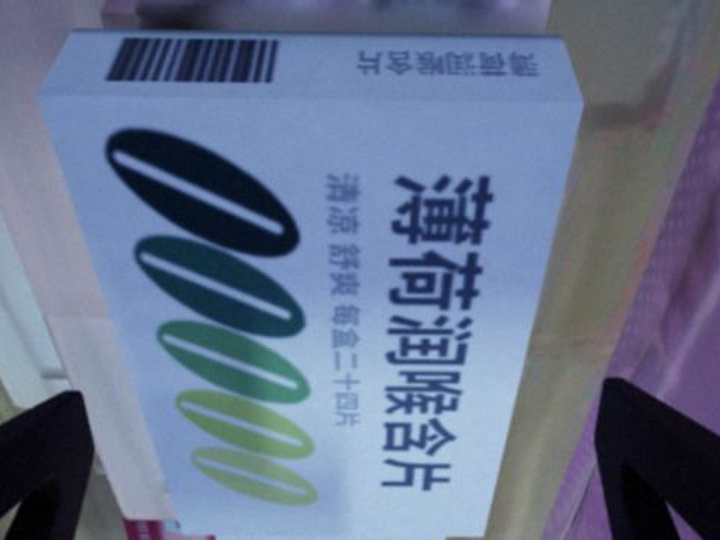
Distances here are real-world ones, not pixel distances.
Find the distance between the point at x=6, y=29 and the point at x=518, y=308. 14.1 cm
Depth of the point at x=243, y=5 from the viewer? 12.5 cm
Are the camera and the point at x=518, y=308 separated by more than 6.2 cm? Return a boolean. True
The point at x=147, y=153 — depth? 12.1 cm
